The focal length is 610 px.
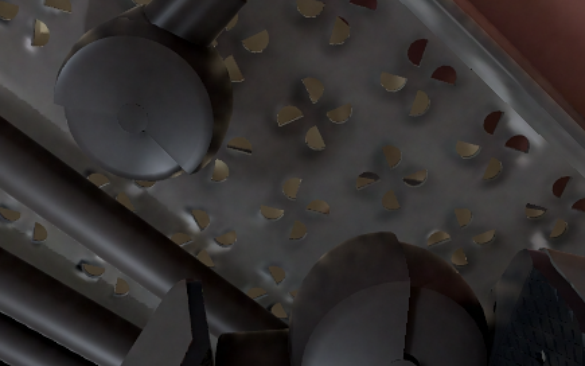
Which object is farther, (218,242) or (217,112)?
(218,242)

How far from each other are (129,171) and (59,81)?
0.071 ft

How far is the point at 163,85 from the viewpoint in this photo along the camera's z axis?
11.7 cm

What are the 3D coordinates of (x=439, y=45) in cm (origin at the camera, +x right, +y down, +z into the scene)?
(3.3, -3.1, 13.9)

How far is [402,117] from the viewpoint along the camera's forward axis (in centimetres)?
14.6

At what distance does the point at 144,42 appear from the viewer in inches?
4.52

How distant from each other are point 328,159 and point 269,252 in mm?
30

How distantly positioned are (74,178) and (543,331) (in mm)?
110

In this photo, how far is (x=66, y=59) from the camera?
0.118 m

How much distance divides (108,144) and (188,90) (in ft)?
0.068

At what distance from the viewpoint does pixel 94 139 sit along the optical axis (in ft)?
0.404

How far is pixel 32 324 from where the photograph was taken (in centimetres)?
15.4

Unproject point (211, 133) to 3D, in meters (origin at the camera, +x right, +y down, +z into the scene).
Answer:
(-0.016, -0.010, 0.121)

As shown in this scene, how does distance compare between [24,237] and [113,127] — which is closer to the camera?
[113,127]

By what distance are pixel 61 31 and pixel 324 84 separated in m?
0.061

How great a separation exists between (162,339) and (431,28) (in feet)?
0.298

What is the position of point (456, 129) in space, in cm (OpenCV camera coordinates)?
(4.0, -1.3, 14.7)

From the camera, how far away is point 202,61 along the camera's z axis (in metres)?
0.120

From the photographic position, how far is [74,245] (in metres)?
0.161

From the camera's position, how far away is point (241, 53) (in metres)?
0.141
